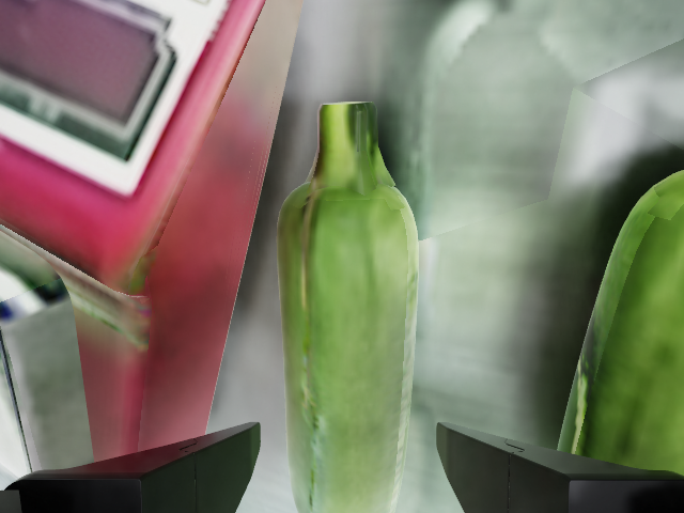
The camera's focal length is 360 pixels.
depth excess of the courgette at (372, 317) over pixel (195, 502) (centimetres): 3.2
pixel (652, 270) depth (centimetres): 9.8
camera-to-pixel (179, 62) distance (centimetres): 9.2
depth at pixel (88, 484) (centimetres): 7.0
spatial distance the courgette at (372, 317) to pixel (300, 309) (centimetres): 2.6
distance from camera to pixel (235, 459) (centimetres): 11.3
